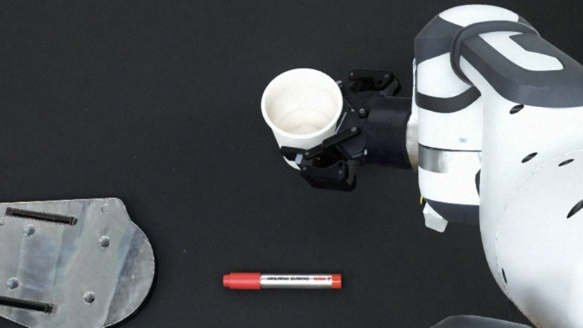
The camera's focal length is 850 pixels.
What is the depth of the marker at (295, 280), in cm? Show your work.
Actual span ≈ 9.4 cm
Edge pixels: (260, 280), (340, 281)
Span in the image = √((340 − 260)² + (281 − 280)²) = 80 px
Distance from the camera = focal length × actual span ÷ span in the image = 850 × 9.4 ÷ 80 = 99.9 cm
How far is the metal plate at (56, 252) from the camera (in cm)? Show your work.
Actual span ≈ 16.6 cm
Edge pixels: (25, 327), (72, 200)
Span in the image = √((72 − 25)² + (327 − 200)²) = 135 px
Distance from the camera = focal length × actual span ÷ span in the image = 850 × 16.6 ÷ 135 = 104.5 cm
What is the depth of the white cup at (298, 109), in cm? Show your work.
Actual span ≈ 8.8 cm
Edge pixels: (268, 125), (339, 89)
Span in the image = √((339 − 268)² + (125 − 89)²) = 80 px
Distance from the camera = focal length × actual span ÷ span in the image = 850 × 8.8 ÷ 80 = 93.5 cm
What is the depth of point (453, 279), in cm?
99.7
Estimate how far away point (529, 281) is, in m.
0.432
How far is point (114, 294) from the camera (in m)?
1.024
